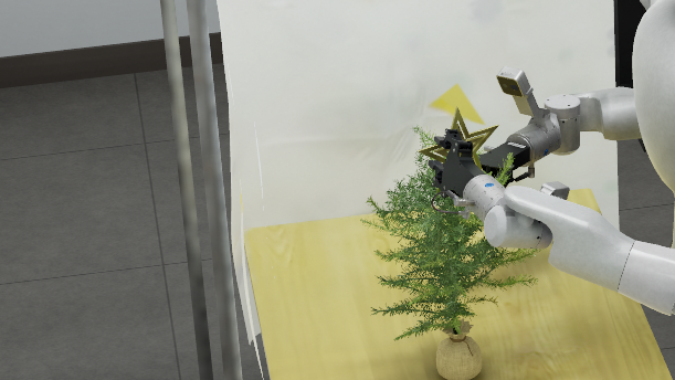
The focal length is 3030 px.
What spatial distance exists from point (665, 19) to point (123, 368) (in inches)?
80.43

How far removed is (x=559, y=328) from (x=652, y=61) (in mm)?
521

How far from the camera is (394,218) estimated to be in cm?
447.7

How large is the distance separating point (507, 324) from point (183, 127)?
0.694 meters

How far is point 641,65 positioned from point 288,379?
733 mm

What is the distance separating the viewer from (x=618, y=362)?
4.653m

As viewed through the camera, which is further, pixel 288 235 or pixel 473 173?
pixel 288 235

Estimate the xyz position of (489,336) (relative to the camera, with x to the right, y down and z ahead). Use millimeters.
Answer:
(239, 230, 4750)

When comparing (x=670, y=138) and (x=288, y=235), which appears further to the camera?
(x=288, y=235)

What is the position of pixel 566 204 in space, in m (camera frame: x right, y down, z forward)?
(0.319, 0.021, 4.226)

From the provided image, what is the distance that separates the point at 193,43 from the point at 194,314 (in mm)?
1552

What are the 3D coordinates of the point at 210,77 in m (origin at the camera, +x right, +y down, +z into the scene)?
(-0.159, -0.141, 3.794)

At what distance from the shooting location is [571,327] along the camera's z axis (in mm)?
4757

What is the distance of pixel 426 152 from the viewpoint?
14.638ft

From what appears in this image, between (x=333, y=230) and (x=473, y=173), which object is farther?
(x=333, y=230)

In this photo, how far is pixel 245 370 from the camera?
6.148m

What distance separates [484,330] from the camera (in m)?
4.766

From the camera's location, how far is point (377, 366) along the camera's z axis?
4.693 m

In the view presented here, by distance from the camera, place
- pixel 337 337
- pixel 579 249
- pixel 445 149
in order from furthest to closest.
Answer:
pixel 337 337, pixel 445 149, pixel 579 249

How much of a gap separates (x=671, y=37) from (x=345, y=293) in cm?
77.4

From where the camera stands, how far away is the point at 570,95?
489.2cm

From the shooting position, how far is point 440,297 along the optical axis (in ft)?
15.072

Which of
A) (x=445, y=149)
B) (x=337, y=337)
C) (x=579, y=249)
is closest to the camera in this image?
(x=579, y=249)
